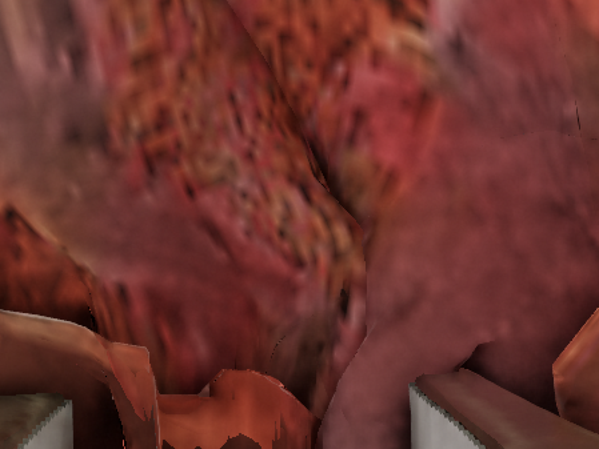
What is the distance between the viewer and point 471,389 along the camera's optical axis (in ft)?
0.29

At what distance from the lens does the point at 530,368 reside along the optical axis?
9.3 centimetres

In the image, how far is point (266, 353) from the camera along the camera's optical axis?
106 mm

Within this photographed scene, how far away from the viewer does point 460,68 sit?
0.11 m

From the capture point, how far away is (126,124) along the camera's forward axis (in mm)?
108

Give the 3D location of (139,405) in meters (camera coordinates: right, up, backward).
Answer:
(-0.012, -0.014, -0.085)

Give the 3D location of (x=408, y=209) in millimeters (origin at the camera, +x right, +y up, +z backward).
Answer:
(11, 1, -110)

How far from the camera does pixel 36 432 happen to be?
74 millimetres

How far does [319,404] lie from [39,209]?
0.103 feet

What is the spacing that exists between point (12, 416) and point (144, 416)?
0.01m

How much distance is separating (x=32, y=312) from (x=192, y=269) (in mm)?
18

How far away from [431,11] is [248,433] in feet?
0.15

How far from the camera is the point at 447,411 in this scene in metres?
0.08

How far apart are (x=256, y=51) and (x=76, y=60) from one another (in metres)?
0.02

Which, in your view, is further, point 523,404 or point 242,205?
point 242,205

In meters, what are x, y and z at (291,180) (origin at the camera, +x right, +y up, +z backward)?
(-0.001, 0.005, -0.117)

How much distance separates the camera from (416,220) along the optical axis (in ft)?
0.35

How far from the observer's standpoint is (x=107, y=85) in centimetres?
10.7
